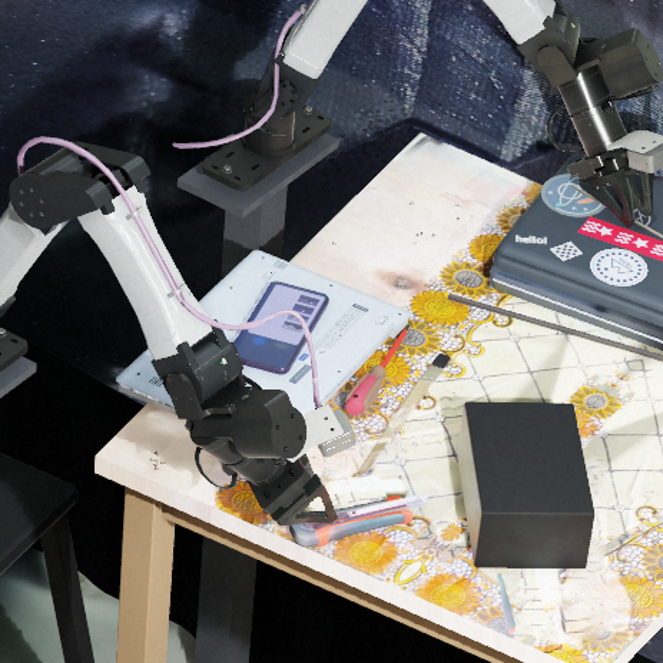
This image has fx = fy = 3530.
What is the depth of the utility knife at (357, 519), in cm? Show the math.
Physical size ≈ 16.5 cm
Edge pixels: (293, 537), (426, 501)
Size in the image = √((426 - 293)² + (537 - 501)²) = 138 px
Depth = focal length · physical size / size in the image = 3530 · 16.5 / 138 = 422.1 cm
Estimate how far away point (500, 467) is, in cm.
400.5
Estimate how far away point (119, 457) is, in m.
4.07
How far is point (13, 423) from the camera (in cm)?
515.8
